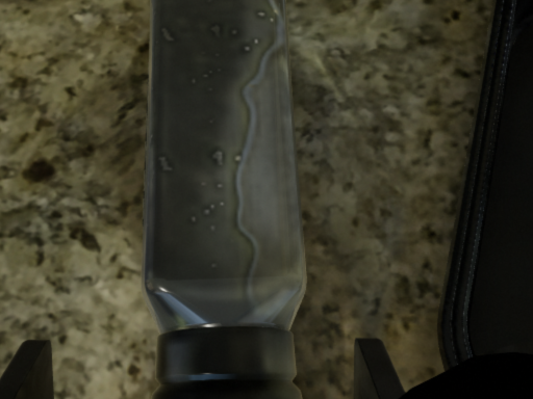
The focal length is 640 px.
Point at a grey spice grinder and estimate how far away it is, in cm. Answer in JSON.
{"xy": [238, 204], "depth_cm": 21.5}
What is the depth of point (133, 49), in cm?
30.3
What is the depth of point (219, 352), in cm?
20.0
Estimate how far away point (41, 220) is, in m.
0.270
